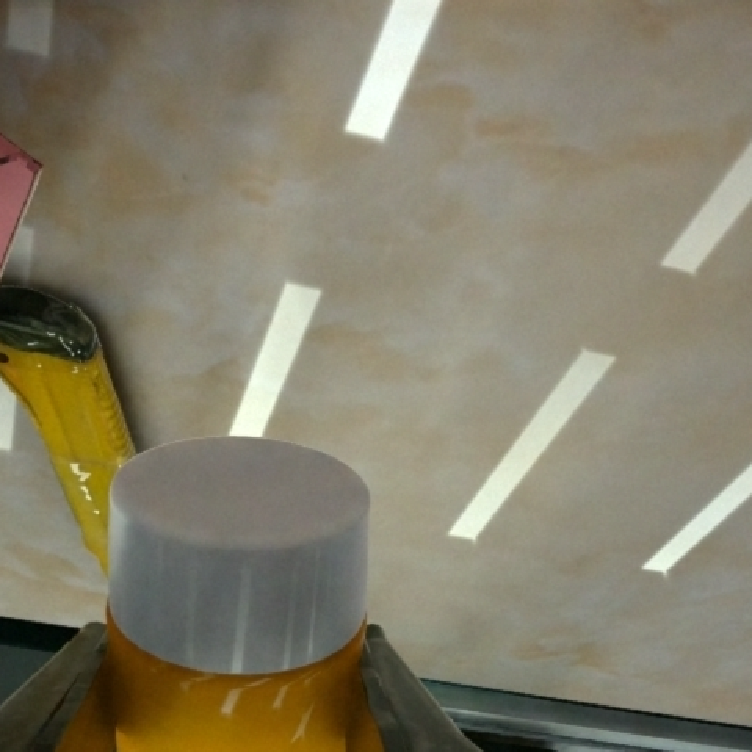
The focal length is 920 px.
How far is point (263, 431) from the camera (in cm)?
26.8
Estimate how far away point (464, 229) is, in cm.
21.4
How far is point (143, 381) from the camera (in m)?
0.253
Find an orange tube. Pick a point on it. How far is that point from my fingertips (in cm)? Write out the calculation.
Where the fingertips would meet: pixel (238, 608), depth ≈ 13.5 cm
Orange tube: pixel (206, 520), depth ≈ 10.0 cm
Forward = object depth − fingertip depth = 10.0 − 13.5 = -3.5 cm
Right of the fingertips ≈ -0.2 cm
Down from the fingertips ≈ -1.8 cm
Straight-line distance = √(forward² + right² + down²) = √((-3.5)² + (-0.2)² + (-1.8)²) = 3.9 cm
